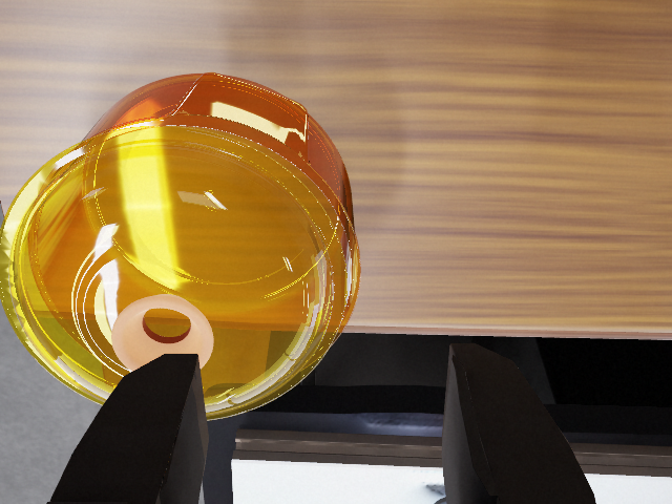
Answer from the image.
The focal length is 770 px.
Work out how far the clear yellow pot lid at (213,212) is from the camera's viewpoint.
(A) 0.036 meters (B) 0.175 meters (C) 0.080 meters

(B)

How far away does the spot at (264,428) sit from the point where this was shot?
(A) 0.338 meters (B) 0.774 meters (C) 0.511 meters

(A)

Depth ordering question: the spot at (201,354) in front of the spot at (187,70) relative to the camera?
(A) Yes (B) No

(A)

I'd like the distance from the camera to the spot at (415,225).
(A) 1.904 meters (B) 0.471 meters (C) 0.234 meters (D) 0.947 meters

(C)

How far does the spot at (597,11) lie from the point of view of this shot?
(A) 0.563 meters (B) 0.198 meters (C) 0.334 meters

(B)

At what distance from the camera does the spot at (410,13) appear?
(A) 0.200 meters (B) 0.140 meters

(A)

